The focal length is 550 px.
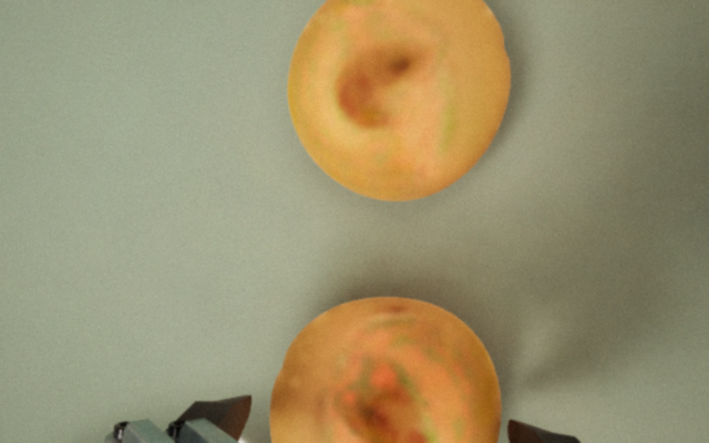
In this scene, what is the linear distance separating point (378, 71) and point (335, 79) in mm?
16

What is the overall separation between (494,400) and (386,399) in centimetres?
4.0

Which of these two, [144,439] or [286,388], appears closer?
[144,439]

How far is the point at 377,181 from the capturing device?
0.212 meters

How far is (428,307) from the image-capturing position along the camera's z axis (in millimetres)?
208

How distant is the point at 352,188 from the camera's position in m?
0.223

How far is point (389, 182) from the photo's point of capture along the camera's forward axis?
0.212 m

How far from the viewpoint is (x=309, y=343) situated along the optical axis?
0.660ft

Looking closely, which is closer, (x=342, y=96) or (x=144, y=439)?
(x=144, y=439)

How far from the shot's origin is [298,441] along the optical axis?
194mm

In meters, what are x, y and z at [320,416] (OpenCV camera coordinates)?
(-0.012, 0.068, 0.191)

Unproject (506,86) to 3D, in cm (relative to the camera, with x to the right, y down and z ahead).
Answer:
(5.9, -5.2, 21.3)

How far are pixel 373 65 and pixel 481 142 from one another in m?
0.051

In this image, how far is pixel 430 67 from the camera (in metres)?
0.200

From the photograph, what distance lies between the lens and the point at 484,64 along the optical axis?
0.665 ft

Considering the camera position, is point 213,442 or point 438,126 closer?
point 213,442

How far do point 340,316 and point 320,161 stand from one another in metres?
0.062

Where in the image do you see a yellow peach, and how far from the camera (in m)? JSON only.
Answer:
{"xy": [418, 85], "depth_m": 0.199}
